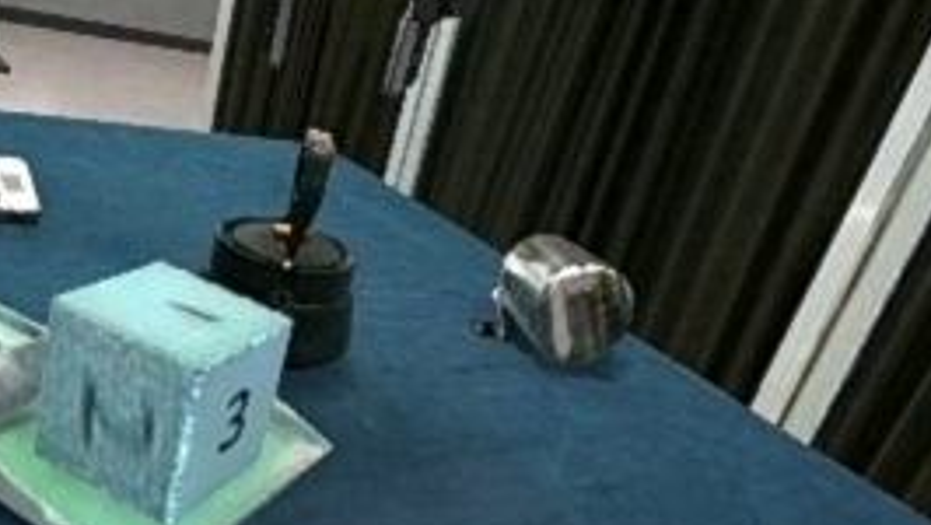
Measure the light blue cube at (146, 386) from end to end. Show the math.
Real span ≈ 10.0 cm
Endpoints: (45, 341), (265, 439)
Span in the image = √((265 − 45)² + (439 − 341)²) = 241 px
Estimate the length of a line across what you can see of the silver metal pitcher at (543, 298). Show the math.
Real span ≈ 9.5 cm
Endpoints: (499, 276), (622, 338)
Span in the image = √((622 − 499)² + (338 − 276)²) = 138 px
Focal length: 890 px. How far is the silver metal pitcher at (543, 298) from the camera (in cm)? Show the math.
Distance = focal length × real span ÷ span in the image = 890 × 9.5 ÷ 138 = 61.3 cm
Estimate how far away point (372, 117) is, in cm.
114.5
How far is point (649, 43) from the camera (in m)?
0.853
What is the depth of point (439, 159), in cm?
106.5
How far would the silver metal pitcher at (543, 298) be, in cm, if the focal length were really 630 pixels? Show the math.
Distance = focal length × real span ÷ span in the image = 630 × 9.5 ÷ 138 = 43.4 cm
